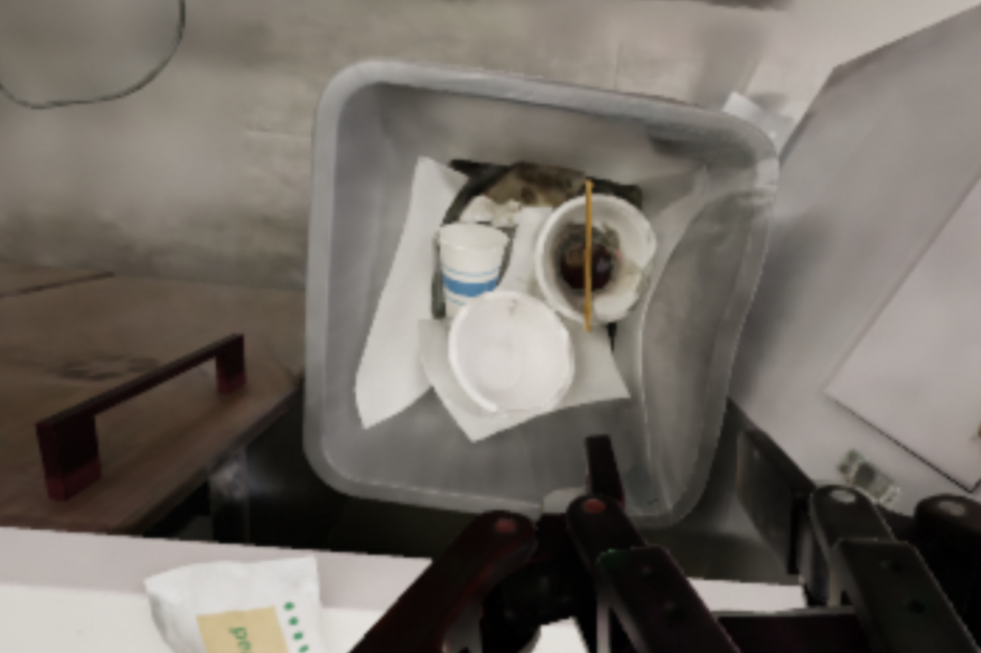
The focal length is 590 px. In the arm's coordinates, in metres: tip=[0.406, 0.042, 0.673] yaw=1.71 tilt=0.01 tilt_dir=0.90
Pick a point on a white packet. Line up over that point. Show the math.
White packet: at (267, 609)
Going straight down, the gripper lands at: (568, 254)
Offset right in the picture ≈ -0.148 m
Offset up in the picture ≈ -0.077 m
Picture right, in the arm's axes = (cos(yaw), sin(yaw)) = (cos(1.71), sin(1.71)) = (-0.139, 0.990)
Picture up, in the arm's axes = (-sin(yaw), cos(yaw)) = (-0.990, -0.139)
Move = offset right × picture right + offset up × picture up = -0.148 × (-0.139, 0.990) + (-0.077) × (-0.990, -0.139) = (0.097, -0.136) m
Target = tip + move = (0.406, 0.042) + (0.097, -0.136) = (0.503, -0.094) m
Distance to move = √(0.097² + (-0.136)²) = 0.167 m
Lined up before the move (within 0.02 m)? 0.167 ≥ 0.02, so no
